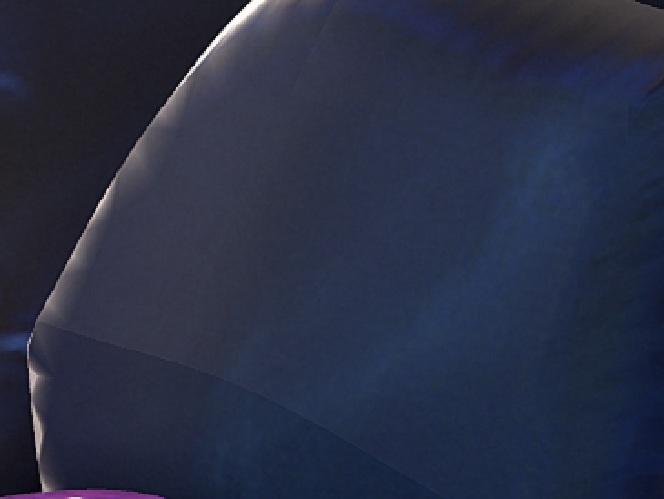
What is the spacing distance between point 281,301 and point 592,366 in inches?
1.79

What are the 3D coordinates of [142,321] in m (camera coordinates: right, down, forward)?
(-0.025, 0.009, 0.582)

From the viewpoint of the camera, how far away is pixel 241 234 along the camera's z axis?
573 mm

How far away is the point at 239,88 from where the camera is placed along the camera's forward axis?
1.925 feet

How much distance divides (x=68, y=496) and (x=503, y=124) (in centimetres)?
7.8

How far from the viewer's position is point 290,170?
0.57m

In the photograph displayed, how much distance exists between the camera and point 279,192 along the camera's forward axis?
571 millimetres

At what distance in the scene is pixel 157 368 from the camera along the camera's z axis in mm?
576

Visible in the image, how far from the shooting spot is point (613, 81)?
0.55 meters

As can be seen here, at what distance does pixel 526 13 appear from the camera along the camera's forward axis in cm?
56.1

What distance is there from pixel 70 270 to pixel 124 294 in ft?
0.04

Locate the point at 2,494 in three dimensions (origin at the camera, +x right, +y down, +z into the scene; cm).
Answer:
(-4.7, 3.5, 62.3)

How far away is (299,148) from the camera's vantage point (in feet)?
1.88

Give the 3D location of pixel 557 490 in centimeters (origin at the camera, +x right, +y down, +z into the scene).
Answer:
(2.8, 3.0, 54.0)

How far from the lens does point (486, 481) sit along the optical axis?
544mm
